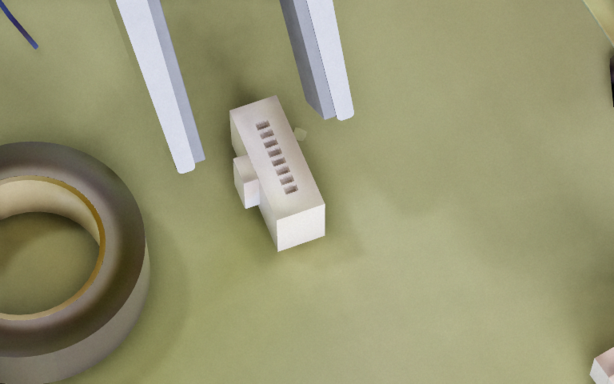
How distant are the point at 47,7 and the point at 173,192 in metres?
0.067

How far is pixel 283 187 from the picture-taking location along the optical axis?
49.7 centimetres

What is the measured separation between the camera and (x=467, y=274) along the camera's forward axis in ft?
1.654

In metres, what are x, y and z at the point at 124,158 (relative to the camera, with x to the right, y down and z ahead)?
(-0.047, -0.009, 0.521)

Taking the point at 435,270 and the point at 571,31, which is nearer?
the point at 435,270

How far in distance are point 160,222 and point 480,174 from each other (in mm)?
83

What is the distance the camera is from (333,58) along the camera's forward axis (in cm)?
48.3

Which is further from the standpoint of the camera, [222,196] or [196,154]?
[222,196]

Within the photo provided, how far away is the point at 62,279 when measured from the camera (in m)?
0.504

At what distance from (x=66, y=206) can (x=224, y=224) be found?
1.57 inches

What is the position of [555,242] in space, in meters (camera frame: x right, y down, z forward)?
(0.062, 0.013, 0.508)

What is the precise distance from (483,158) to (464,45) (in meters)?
0.035

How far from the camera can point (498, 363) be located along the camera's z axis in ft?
1.616

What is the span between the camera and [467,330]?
1.630 feet

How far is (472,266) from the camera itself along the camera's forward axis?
50.5cm

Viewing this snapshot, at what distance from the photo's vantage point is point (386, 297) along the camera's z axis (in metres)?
0.501

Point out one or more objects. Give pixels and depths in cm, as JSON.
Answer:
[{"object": "white housing", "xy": [268, 182], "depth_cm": 49.8}, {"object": "dark grey tape roll", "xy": [22, 182], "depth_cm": 49.9}]
